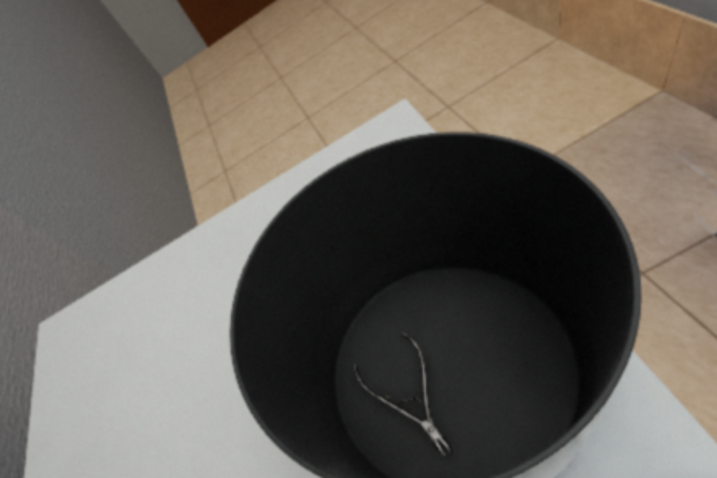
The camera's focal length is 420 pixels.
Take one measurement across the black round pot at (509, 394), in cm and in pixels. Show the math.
Real span ~ 22.9 cm
Opposite edges: (265, 230), (607, 401)
Span in the image = sqrt((607 - 265)**2 + (401 - 230)**2) = 382 px
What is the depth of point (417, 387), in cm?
33.4
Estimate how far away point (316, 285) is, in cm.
33.3
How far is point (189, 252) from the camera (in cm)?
53.1
